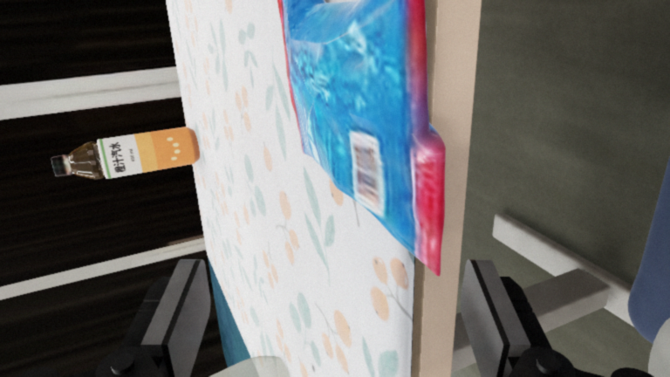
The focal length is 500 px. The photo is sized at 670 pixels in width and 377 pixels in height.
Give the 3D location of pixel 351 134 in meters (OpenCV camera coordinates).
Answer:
(0.008, -0.025, 0.236)

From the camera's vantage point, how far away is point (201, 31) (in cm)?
61.5

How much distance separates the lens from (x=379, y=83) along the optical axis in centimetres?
20.3

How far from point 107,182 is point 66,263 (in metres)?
0.306

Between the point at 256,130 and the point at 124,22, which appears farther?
the point at 124,22

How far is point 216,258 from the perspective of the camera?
0.904 metres

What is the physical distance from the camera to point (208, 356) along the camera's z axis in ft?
5.153

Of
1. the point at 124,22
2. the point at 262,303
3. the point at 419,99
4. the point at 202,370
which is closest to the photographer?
the point at 419,99

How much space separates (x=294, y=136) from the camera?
38.3 centimetres

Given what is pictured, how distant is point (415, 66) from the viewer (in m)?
0.184

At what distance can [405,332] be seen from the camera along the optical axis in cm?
28.2

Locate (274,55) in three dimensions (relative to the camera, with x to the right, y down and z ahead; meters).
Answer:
(-0.047, -0.103, 0.386)

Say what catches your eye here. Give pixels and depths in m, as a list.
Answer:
- orange drink bottle [179, 152]: 0.800 m
- blue snack bag [358, 137]: 0.231 m

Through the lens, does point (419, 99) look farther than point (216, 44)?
No

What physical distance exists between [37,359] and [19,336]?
84 mm

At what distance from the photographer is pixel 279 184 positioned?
0.446 meters

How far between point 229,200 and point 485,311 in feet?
1.888

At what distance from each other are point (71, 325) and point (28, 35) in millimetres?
787
